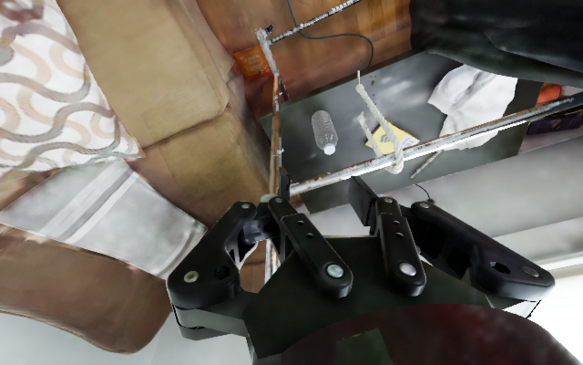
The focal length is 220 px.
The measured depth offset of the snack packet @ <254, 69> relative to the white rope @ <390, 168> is 63 centimeters.
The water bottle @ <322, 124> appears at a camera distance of 65 centimeters.
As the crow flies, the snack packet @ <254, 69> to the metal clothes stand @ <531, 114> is 98 centimeters.
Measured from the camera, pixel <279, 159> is 49 centimeters away.
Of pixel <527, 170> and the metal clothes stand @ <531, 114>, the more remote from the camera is pixel <527, 170>.
